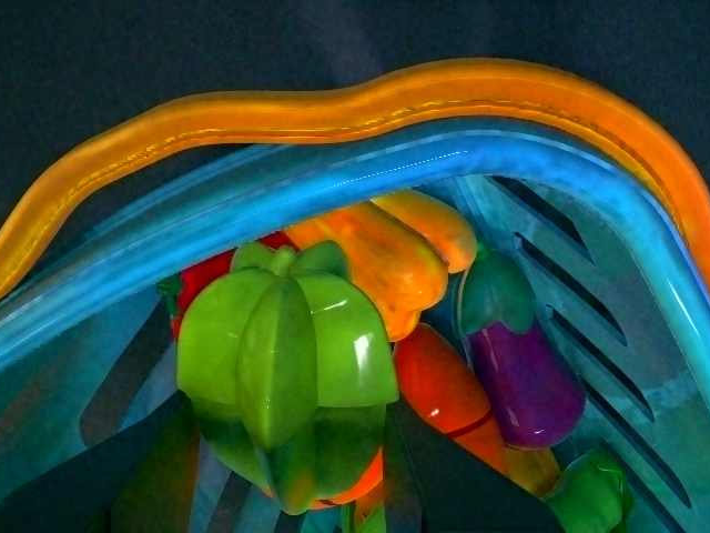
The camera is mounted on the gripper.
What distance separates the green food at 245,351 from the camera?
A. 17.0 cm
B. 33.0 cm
A. 17.0 cm

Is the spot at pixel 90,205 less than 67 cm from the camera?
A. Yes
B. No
A. Yes

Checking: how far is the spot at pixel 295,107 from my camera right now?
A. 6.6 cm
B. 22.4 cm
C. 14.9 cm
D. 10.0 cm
C. 14.9 cm

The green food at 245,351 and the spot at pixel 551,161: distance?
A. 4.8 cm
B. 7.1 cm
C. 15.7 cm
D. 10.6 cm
B. 7.1 cm

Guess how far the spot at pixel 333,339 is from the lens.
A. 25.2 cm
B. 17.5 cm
B. 17.5 cm

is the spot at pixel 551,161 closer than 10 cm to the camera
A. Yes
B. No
B. No

